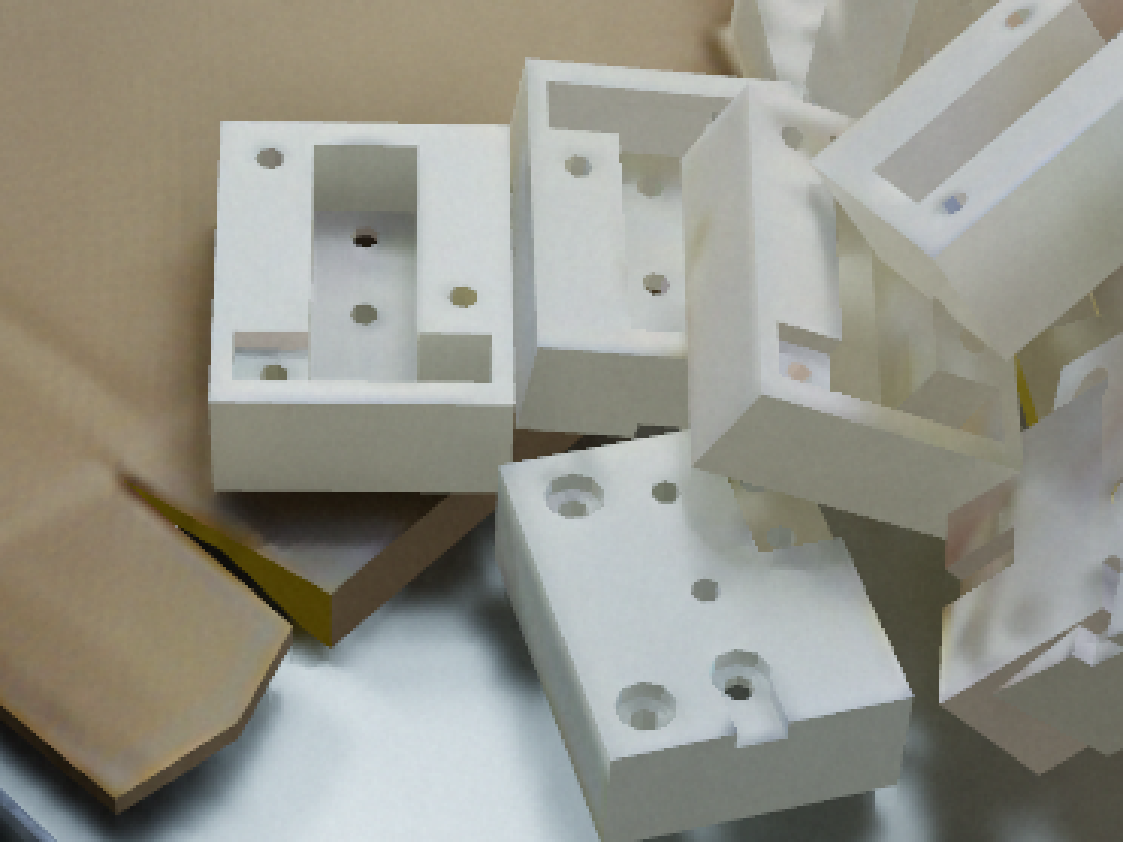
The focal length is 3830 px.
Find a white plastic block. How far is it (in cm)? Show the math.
Pixel: (366, 324)
Opposite edges: (215, 306), (512, 306)
Apparent size = 512 - 215 = 297 px
Physical size ≈ 2.7 cm
Distance = focal length × physical size / apparent size = 3830 × 2.7 / 297 = 34.8 cm
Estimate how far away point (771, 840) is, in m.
0.339
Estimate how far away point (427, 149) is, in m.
0.360
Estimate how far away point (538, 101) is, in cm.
36.3
